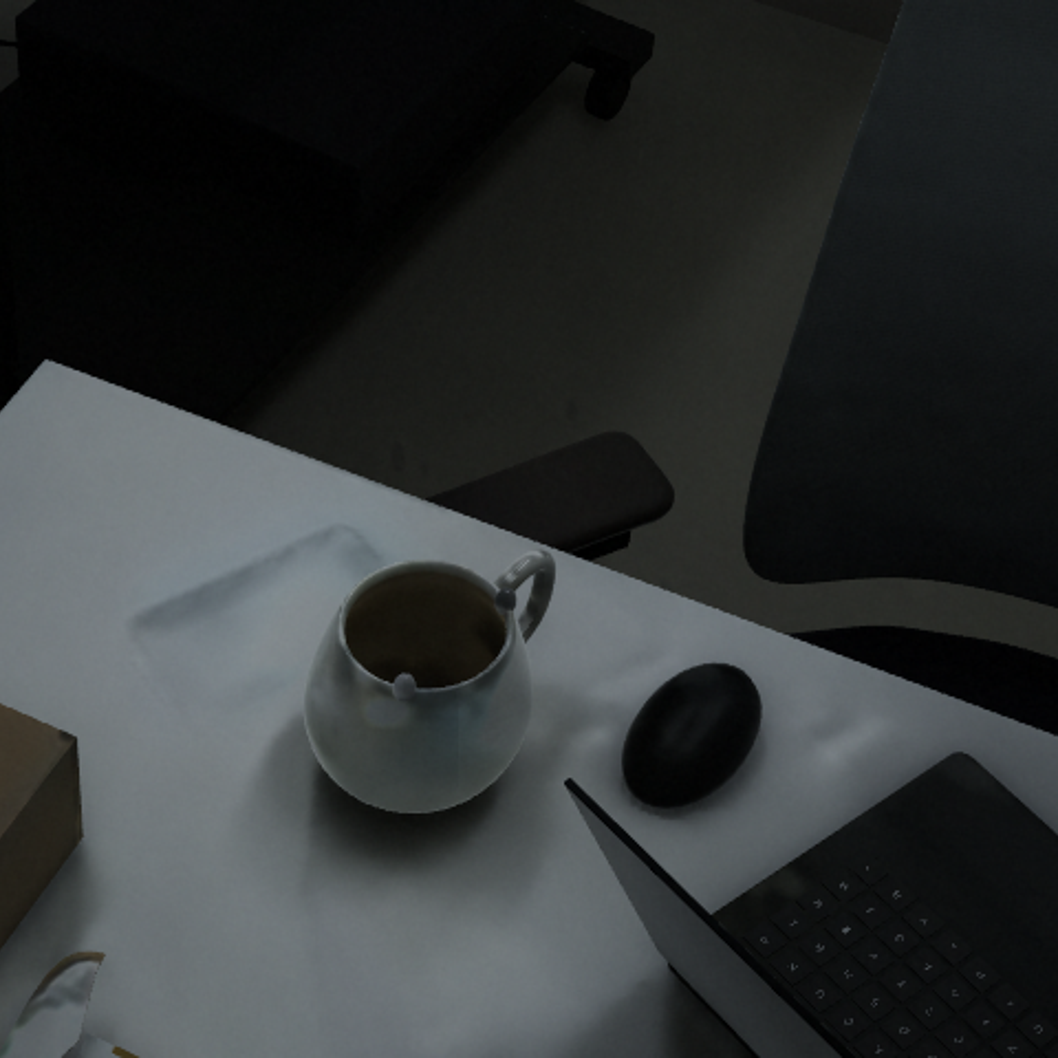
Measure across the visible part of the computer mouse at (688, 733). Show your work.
Real size ≈ 5.9 cm
Opposite edges: (652, 696), (733, 778)
Size in the image = √((733 - 652)² + (778 - 696)²) = 115 px
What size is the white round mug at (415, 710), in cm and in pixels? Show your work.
Real size ≈ 12.6 cm
Opposite edges: (398, 810), (442, 560)
Size in the image = √((442 - 398)² + (810 - 560)²) = 254 px
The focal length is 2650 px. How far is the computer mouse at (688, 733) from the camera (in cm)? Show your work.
Distance from the camera = focal length × real size / size in the image = 2650 × 5.9 / 115 = 136.0 cm
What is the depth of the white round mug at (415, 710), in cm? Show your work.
Distance from the camera = focal length × real size / size in the image = 2650 × 12.6 / 254 = 131.5 cm
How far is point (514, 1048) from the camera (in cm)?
124.9
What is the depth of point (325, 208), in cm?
257.1
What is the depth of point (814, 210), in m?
2.84
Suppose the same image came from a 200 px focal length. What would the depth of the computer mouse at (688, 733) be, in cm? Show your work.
Distance from the camera = focal length × real size / size in the image = 200 × 5.9 / 115 = 10.3 cm
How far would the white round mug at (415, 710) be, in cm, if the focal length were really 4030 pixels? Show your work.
Distance from the camera = focal length × real size / size in the image = 4030 × 12.6 / 254 = 199.9 cm
